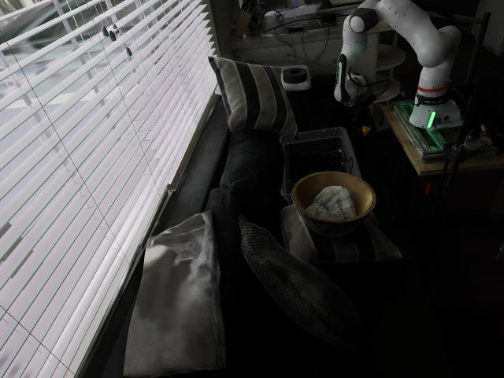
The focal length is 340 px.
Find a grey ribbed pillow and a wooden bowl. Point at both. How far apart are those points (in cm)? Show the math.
Grey ribbed pillow: at (292, 279), depth ≈ 95.2 cm
Wooden bowl: at (346, 226), depth ≈ 117.7 cm
Offset across the image ≈ 24.8 cm
Depth offset = 117.7 - 95.2 = 22.5 cm
Straight-line distance = sqrt(offset across the image^2 + depth offset^2) = sqrt(24.8^2 + 22.5^2) = 33.5 cm
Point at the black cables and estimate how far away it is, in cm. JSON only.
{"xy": [330, 162], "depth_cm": 183.9}
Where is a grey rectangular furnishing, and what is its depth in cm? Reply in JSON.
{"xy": [189, 303], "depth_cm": 90.3}
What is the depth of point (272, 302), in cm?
137.7
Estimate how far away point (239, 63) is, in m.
1.754
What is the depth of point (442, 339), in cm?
115.3
